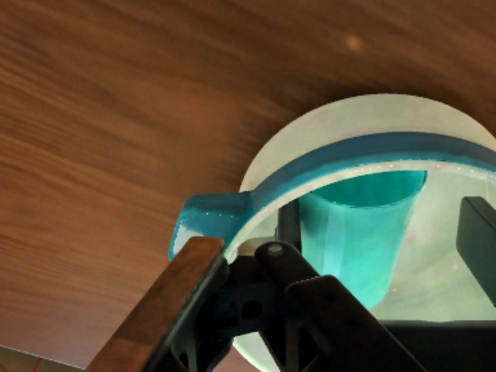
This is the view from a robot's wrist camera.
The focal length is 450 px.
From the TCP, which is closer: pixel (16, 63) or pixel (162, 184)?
pixel (162, 184)
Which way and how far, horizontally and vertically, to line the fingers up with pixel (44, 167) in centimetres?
left 14.4; up 0.6
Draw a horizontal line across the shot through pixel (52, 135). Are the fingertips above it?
no
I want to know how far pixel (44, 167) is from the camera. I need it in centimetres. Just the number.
20.5
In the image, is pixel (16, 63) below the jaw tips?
no
